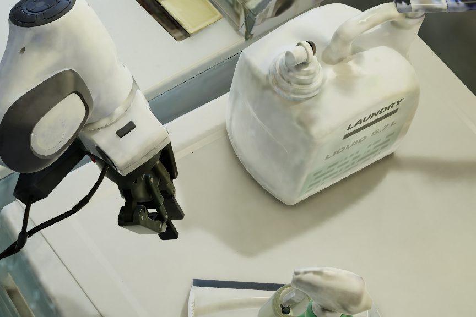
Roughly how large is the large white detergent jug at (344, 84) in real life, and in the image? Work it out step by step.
Real span ≈ 26.3 cm
Endpoints: (231, 144), (409, 50)
Apparent span = sqrt((409 - 231)^2 + (144 - 50)^2) = 201 px
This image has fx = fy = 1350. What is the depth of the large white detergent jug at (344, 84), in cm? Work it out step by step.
Depth = focal length * real span / apparent span = 1350 * 26.3 / 201 = 176.6 cm
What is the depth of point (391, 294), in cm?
172.0
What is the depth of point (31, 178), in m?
1.43
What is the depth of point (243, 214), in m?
1.75
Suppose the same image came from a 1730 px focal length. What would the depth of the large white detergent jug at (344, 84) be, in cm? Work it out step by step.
Depth = focal length * real span / apparent span = 1730 * 26.3 / 201 = 226.4 cm
